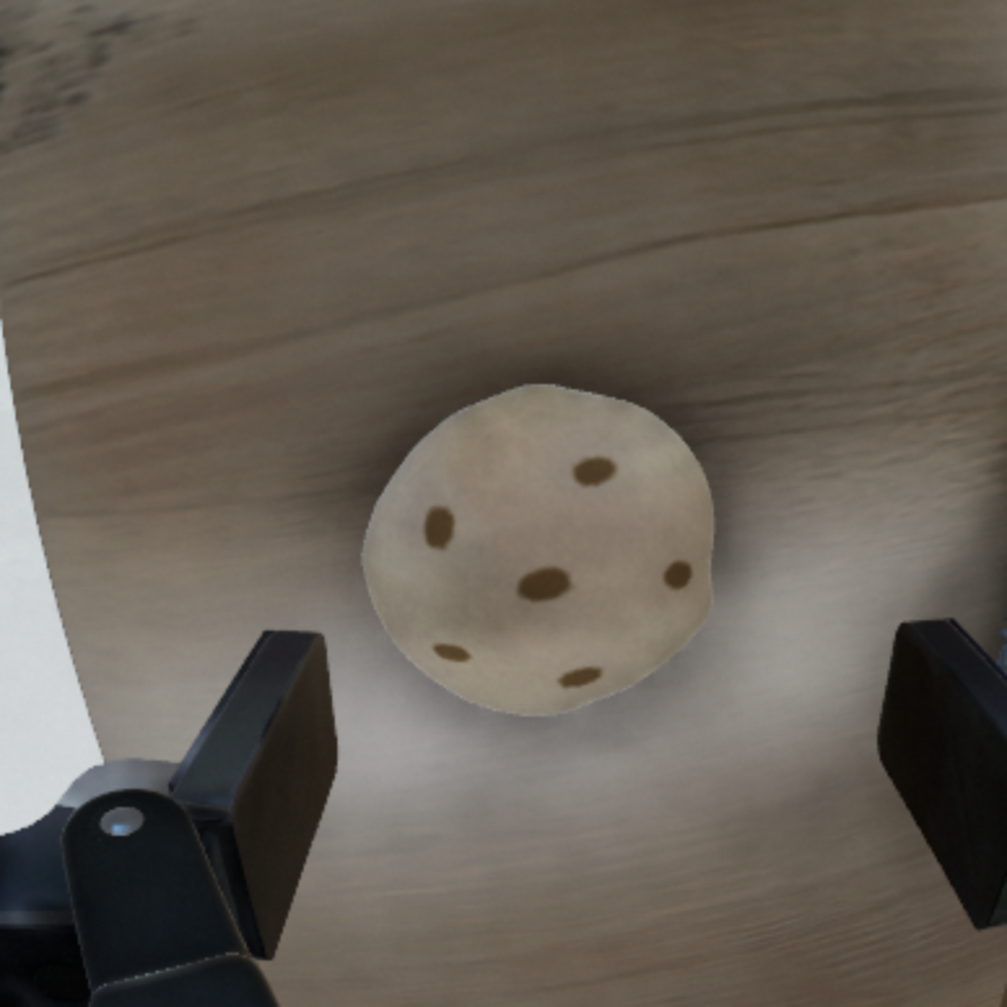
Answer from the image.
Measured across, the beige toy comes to five centimetres.
